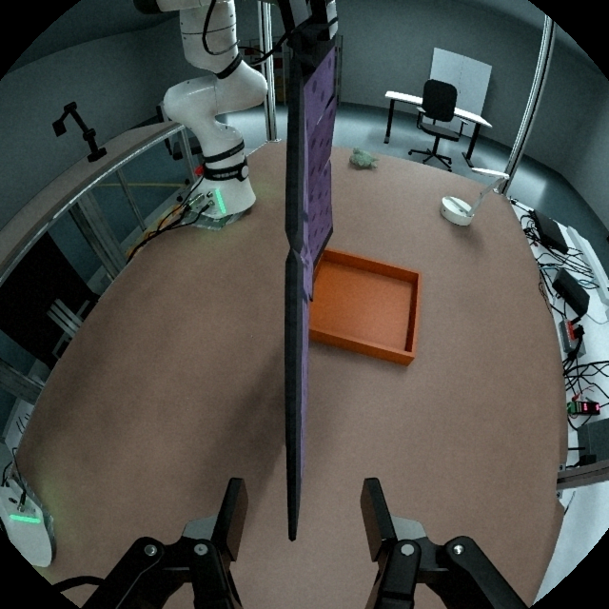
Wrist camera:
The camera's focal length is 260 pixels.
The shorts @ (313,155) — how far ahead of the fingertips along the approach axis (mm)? 103 millimeters.
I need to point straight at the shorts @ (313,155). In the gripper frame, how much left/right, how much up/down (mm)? 7 millimeters right / 187 millimeters up.
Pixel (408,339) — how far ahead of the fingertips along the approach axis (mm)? 365 millimeters.
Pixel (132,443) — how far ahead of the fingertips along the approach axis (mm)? 213 millimeters.
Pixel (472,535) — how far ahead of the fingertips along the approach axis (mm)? 86 millimeters.
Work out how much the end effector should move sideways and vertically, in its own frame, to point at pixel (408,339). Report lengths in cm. 20.2 centimeters right / 4.3 centimeters down.
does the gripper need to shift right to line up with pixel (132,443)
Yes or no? No.
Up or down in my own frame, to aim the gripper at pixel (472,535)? Down.
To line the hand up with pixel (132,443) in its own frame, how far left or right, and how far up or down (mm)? 311 millimeters left / 204 millimeters down.
